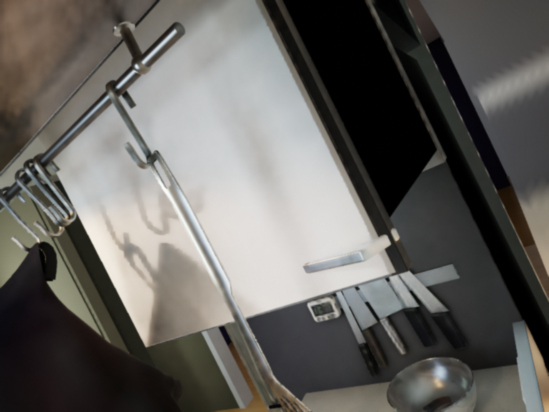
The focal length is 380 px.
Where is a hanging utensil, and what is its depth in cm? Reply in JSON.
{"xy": [219, 281], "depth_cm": 30.3}
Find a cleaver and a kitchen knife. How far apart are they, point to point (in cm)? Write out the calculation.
Cleaver: at (386, 297), depth ≈ 97.6 cm
Kitchen knife: at (412, 310), depth ≈ 94.7 cm
Difference in the image plane ≈ 6.0 cm
Depth difference = 97.6 - 94.7 = 2.9 cm
Total distance = √(difference in the image plane² + depth difference²) = √(6.0² + 2.9²) = 6.7 cm
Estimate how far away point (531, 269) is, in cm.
198.3
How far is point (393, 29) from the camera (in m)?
1.208
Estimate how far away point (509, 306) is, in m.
0.857
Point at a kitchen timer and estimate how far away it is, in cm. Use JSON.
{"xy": [325, 310], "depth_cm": 104.8}
